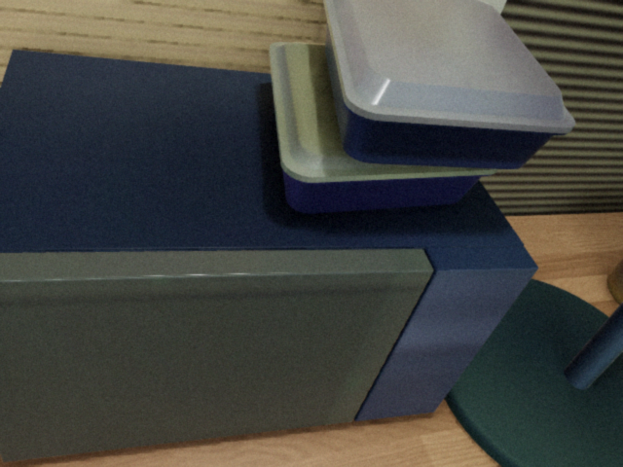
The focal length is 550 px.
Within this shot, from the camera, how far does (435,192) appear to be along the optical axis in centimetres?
44.9

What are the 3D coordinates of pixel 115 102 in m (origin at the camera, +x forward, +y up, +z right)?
(0.480, 0.115, -0.173)

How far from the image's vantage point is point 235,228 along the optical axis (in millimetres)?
397

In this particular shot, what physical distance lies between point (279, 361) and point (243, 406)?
72mm

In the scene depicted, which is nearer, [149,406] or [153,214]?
[153,214]

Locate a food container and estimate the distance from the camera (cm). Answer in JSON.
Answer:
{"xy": [502, 153], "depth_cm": 40.1}

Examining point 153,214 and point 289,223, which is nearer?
point 153,214

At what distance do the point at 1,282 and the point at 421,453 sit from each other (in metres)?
0.438

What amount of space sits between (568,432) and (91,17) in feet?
2.178

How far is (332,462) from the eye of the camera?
543mm

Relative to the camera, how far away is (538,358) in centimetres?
66.0

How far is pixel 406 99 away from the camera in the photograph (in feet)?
1.137

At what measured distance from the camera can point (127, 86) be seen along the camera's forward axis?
1.654 ft

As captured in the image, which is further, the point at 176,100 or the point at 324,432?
the point at 324,432

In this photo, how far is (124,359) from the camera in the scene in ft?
1.317

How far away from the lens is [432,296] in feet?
1.428

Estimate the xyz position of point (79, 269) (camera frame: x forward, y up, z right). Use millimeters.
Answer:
(340, -22, -145)

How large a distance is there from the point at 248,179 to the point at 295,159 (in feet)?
0.233

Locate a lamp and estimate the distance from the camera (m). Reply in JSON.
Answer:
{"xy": [596, 353], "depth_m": 0.604}
